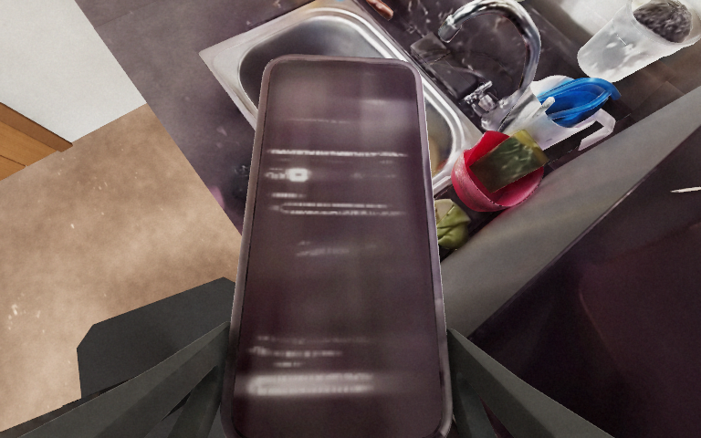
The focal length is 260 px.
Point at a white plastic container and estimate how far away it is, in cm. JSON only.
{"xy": [525, 109], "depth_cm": 40.7}
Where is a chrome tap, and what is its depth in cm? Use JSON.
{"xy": [528, 34], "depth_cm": 34.6}
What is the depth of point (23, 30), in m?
1.023
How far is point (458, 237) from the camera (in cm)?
44.2
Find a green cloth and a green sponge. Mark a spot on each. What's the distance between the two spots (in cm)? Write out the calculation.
Green cloth: pixel (446, 228), depth ≈ 43.8 cm
Green sponge: pixel (512, 152), depth ≈ 42.8 cm
Gap in the image plane ≈ 16.2 cm
Depth gap = 43.8 - 42.8 = 1.0 cm
Distance = sqrt(gap in the image plane^2 + depth gap^2) = sqrt(16.2^2 + 1.0^2) = 16.2 cm
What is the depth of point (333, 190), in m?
0.114
